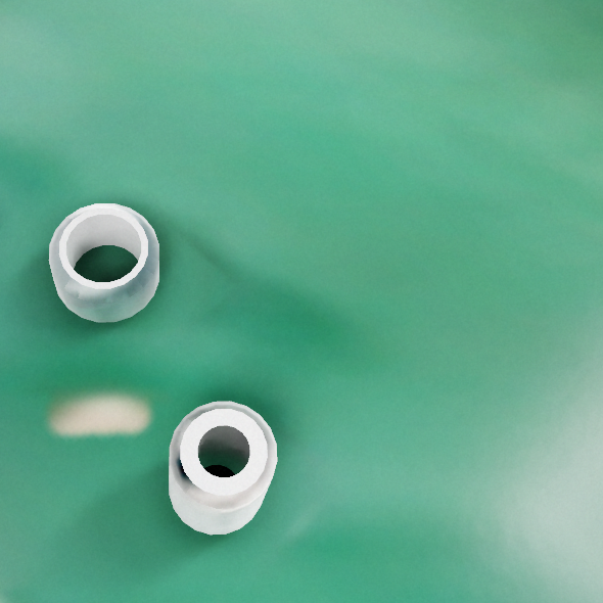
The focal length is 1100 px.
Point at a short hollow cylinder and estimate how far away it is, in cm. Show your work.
Location: (116, 298)
Opposite edges: (104, 203), (104, 321)
Span in the image = 321 - 203 = 118 px
Actual span ≈ 3.7 cm
Depth = focal length · actual span / span in the image = 1100 · 3.7 / 118 = 34.5 cm
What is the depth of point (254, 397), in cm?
34.7
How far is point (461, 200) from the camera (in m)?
0.384
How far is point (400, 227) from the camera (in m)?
0.377
